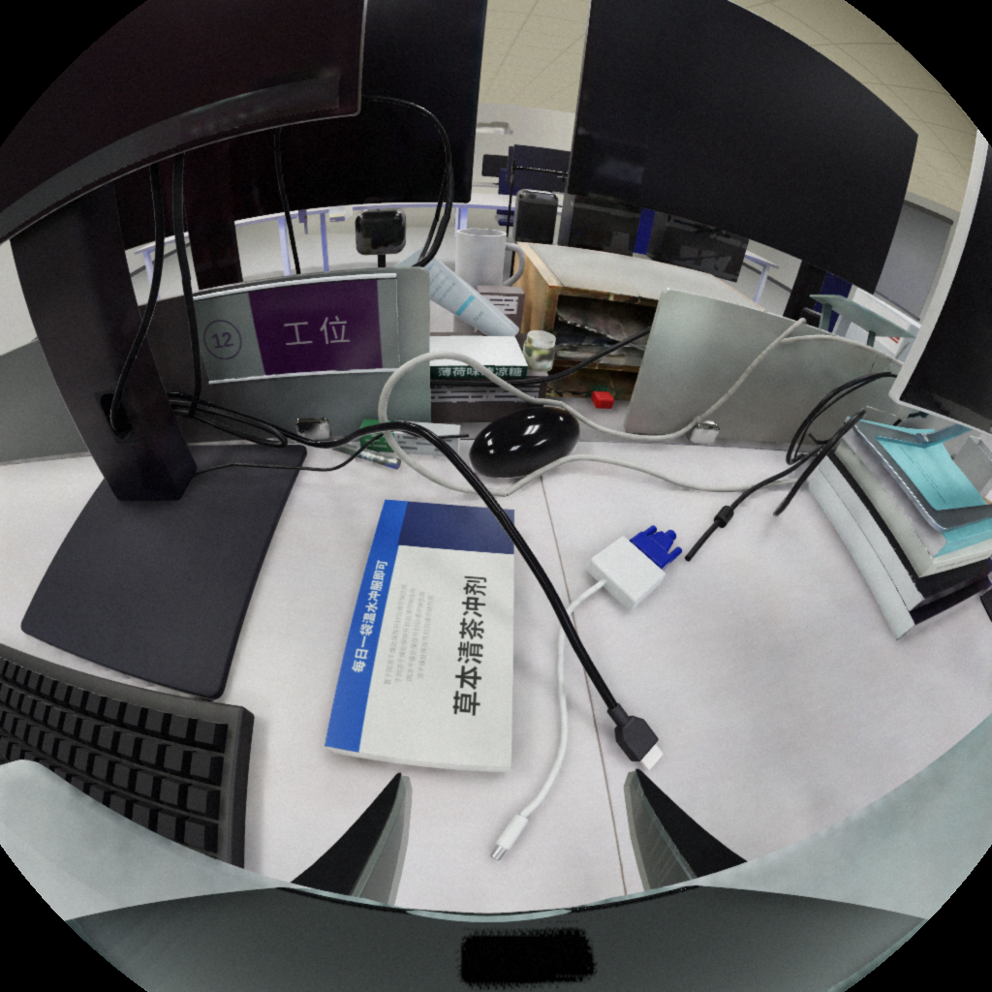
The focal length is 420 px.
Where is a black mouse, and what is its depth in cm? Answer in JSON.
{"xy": [513, 440], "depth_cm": 34.4}
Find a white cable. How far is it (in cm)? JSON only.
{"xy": [501, 849], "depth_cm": 15.9}
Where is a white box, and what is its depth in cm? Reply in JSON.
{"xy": [430, 604], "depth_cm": 24.8}
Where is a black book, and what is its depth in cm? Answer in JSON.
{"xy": [882, 540], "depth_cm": 28.7}
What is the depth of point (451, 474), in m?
0.364
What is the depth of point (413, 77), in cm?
30.2
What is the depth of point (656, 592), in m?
0.291
